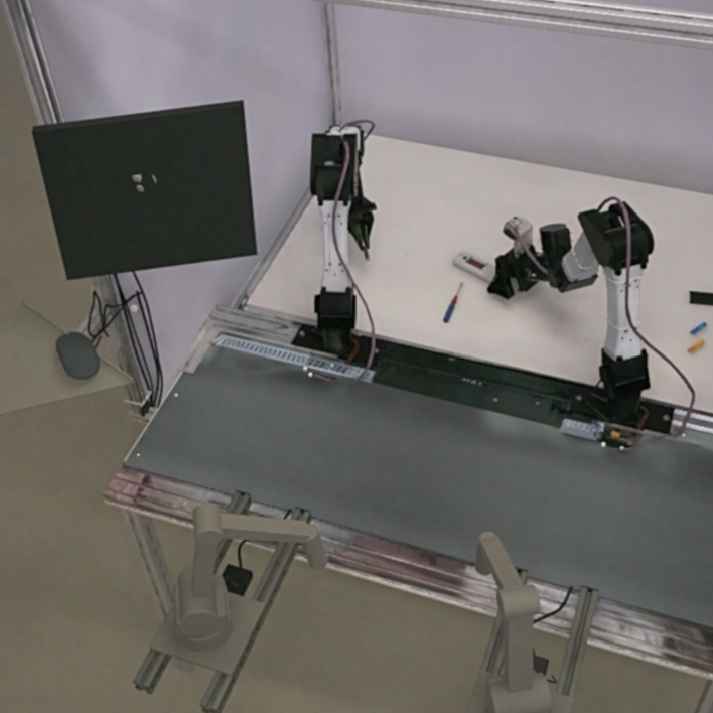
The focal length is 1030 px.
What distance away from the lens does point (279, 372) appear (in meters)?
2.21

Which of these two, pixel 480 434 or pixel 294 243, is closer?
pixel 480 434

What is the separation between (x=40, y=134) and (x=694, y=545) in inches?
52.02

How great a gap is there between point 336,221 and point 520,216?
2.065 ft

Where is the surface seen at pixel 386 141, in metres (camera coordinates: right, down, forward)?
(0.080, -0.579, 2.785)

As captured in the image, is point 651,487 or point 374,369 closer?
point 651,487

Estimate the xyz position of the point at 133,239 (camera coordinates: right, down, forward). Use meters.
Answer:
(-0.376, -0.198, 1.738)

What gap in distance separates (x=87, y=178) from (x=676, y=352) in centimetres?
126.6

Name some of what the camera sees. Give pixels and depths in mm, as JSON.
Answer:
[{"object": "white remote control", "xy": [482, 273], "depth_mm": 2369}]

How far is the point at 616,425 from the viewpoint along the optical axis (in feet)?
6.76

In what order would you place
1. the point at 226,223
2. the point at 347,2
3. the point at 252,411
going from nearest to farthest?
the point at 347,2
the point at 226,223
the point at 252,411

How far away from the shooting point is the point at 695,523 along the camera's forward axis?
1.90 metres

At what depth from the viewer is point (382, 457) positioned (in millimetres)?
2038

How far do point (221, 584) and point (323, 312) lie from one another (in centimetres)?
68.6

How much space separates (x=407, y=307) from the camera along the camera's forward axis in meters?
2.33

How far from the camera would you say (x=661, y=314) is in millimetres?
2275

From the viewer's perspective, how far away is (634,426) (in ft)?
6.75

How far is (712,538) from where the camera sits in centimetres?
187.1
